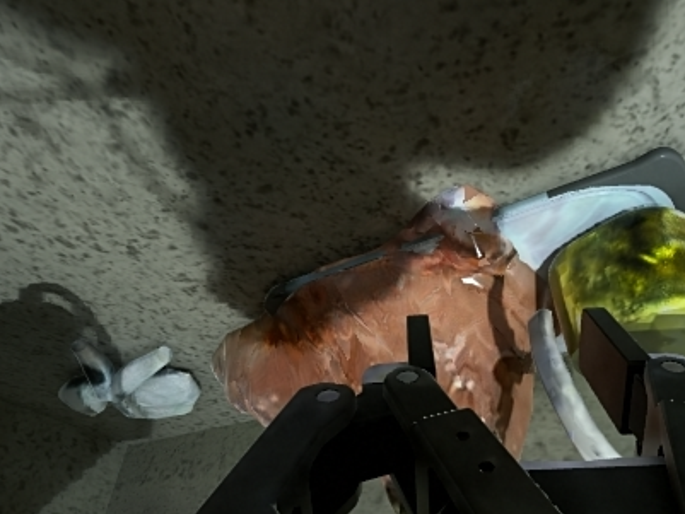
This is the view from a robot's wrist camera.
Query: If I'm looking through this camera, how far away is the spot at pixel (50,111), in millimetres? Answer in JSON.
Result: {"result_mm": 295}
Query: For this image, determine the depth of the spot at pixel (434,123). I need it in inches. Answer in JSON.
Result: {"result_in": 10.6}
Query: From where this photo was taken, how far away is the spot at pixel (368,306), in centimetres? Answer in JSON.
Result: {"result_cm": 35.1}
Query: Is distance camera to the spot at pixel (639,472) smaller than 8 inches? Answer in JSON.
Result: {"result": true}
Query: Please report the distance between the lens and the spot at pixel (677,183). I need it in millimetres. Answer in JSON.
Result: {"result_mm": 269}
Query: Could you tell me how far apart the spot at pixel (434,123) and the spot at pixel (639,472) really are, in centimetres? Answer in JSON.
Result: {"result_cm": 21.4}
